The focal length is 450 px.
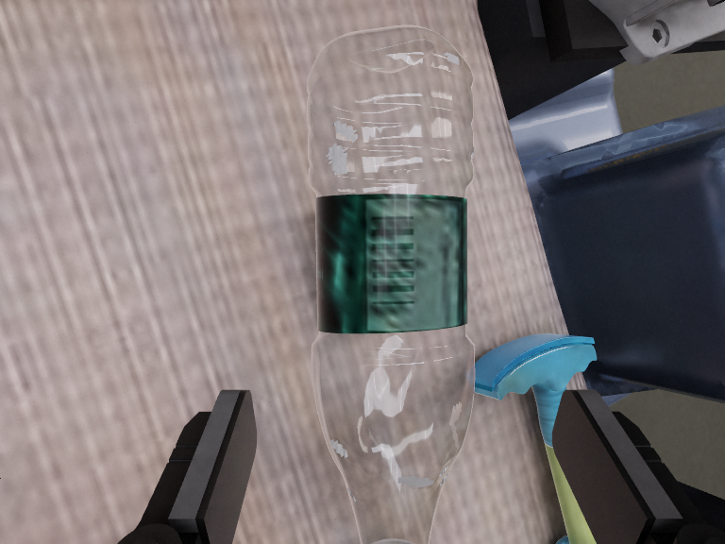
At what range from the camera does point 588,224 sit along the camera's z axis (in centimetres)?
39.5

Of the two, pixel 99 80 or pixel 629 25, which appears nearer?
pixel 99 80

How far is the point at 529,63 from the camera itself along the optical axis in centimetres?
30.9

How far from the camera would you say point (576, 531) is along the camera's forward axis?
238 millimetres

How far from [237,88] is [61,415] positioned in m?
0.149

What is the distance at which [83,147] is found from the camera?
0.175m

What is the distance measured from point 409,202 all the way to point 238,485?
9.7 cm

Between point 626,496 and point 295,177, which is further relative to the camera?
point 295,177

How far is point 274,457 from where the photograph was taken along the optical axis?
7.82 inches

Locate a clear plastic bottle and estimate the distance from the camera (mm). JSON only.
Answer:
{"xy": [401, 83], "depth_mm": 147}

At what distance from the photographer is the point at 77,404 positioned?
6.76 inches

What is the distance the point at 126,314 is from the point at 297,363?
7.3 cm

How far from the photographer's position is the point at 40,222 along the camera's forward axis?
0.553 ft

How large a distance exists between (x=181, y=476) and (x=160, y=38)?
0.565 feet

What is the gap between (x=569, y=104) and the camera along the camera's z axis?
2.423 feet

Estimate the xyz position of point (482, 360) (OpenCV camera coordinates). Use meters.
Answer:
(0.062, 0.045, 0.232)

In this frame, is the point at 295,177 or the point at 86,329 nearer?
the point at 86,329

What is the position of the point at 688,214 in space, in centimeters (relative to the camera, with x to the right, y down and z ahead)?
(23.0, -4.0, 31.8)
